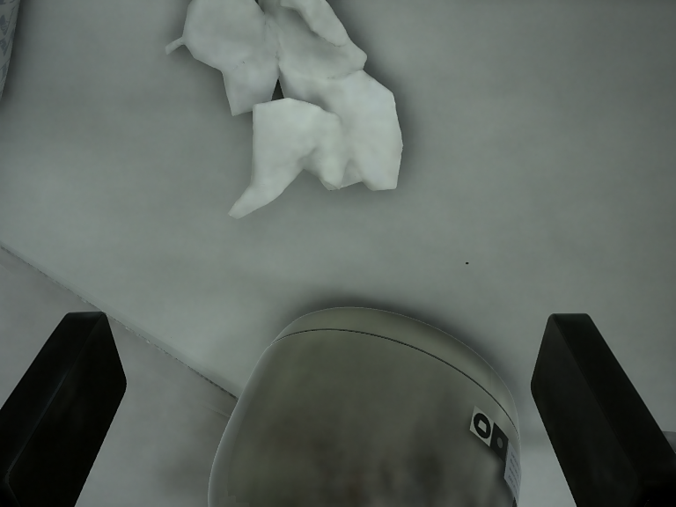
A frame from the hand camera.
Give me the depth of the spot at pixel (328, 285). Answer in centimeters. 29.2
In terms of distance to the camera, which is greater: the spot at pixel (415, 312) or the crumpled white tissue at (324, 138)? spot at pixel (415, 312)
Guess how far the spot at pixel (115, 138) is from the lens. Answer in centimeters. 27.4
I need the actual distance from the crumpled white tissue at (324, 138) to the spot at pixel (415, 312), not the on-screen one. Answer in centimeters. 12.4
